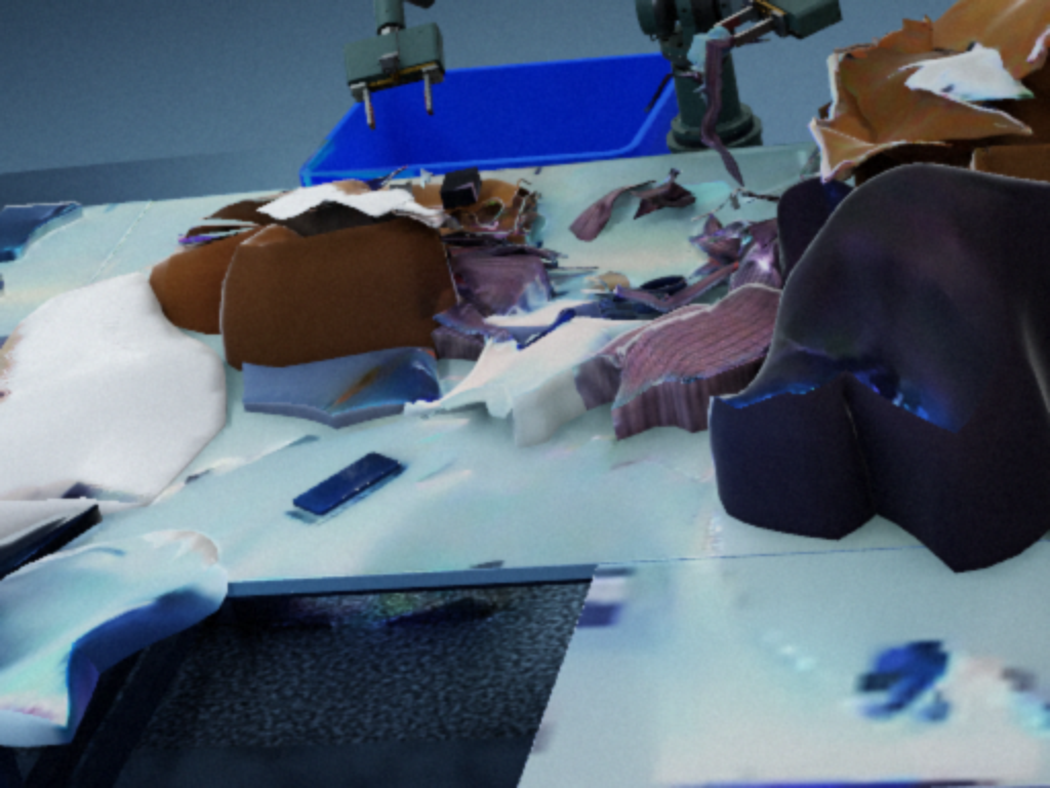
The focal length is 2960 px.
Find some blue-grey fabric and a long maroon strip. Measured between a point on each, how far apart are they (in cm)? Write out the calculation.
Blue-grey fabric: pixel (347, 380), depth ≈ 409.7 cm
Long maroon strip: pixel (710, 68), depth ≈ 438.5 cm
Gap across the image ≈ 69.7 cm
Depth gap = 438.5 − 409.7 = 28.8 cm
Total distance = √(gap across the image² + depth gap²) = √(69.7² + 28.8²) = 75.4 cm
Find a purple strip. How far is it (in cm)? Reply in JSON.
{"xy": [587, 220], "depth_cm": 447.6}
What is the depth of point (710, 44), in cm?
436.1
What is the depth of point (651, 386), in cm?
384.1
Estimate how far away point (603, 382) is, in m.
3.94
